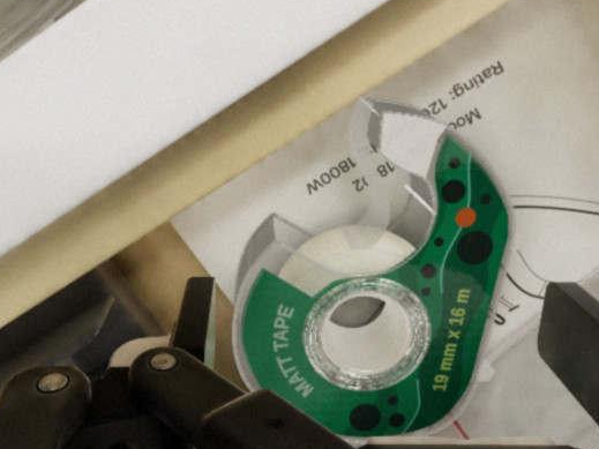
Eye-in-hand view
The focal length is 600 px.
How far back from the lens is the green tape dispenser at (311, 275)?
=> 16 cm
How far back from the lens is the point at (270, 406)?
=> 9 cm
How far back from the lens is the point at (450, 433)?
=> 20 cm
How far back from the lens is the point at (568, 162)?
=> 18 cm
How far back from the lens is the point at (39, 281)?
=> 10 cm
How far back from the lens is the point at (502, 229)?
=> 16 cm
